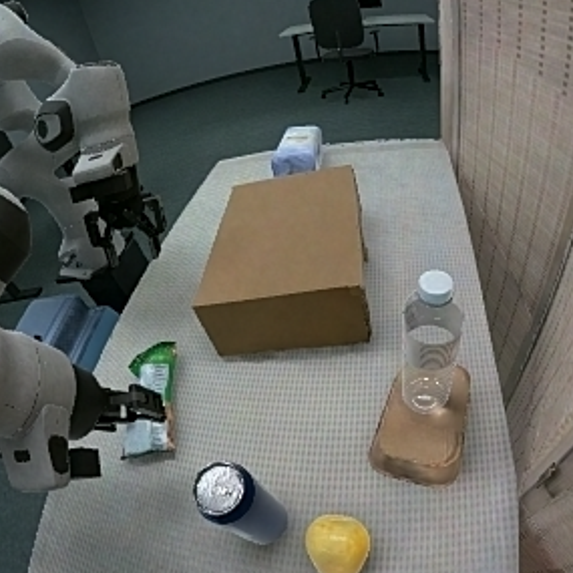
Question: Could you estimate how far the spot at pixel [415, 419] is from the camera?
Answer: 43.5 cm

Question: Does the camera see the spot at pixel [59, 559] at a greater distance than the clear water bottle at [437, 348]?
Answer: yes

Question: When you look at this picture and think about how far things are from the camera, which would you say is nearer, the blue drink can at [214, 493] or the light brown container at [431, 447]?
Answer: the blue drink can

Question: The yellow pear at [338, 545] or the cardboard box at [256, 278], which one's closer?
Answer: the yellow pear

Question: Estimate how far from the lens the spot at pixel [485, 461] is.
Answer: 41.3 cm

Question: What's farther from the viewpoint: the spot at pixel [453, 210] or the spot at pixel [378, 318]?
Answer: the spot at pixel [453, 210]

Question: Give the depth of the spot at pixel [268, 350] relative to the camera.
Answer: 62.3 cm

